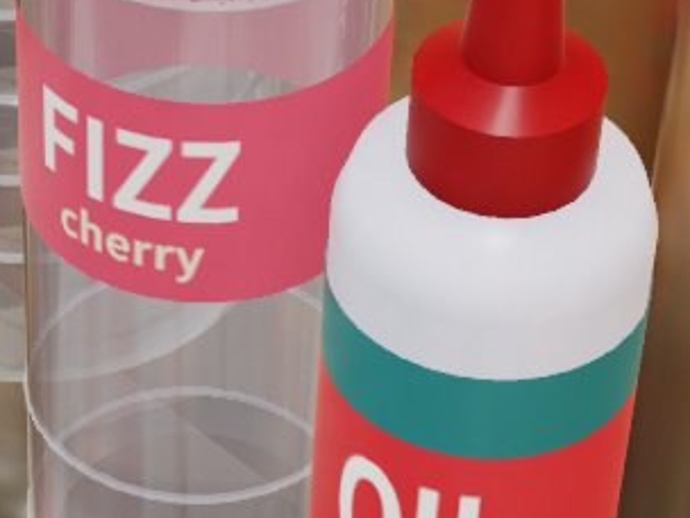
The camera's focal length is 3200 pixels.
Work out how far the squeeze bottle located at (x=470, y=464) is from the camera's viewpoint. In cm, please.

37.3 centimeters

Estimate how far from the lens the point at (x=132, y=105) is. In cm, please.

37.7 centimeters

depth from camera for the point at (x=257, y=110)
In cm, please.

37.7 centimeters

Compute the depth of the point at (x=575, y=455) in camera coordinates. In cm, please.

37.6 centimeters

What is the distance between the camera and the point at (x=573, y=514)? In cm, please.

38.4 centimeters

